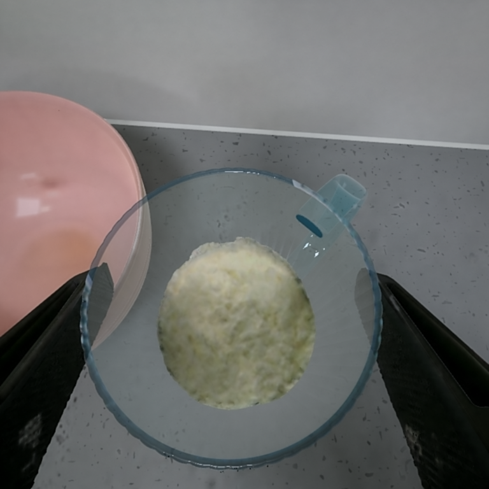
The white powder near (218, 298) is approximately 7 centimetres in width.
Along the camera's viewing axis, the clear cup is 12 centimetres out.
